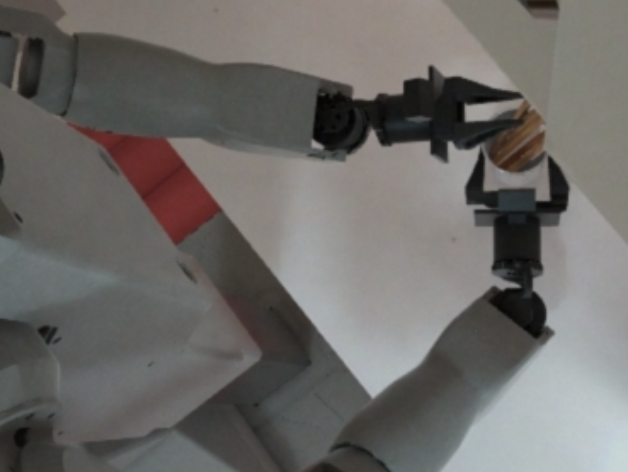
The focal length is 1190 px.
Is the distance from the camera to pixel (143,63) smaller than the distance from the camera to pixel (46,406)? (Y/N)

N

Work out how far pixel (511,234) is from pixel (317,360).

0.69 m

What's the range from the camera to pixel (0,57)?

1.22 m

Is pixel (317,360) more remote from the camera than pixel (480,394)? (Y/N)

Y

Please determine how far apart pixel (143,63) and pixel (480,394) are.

0.50 m

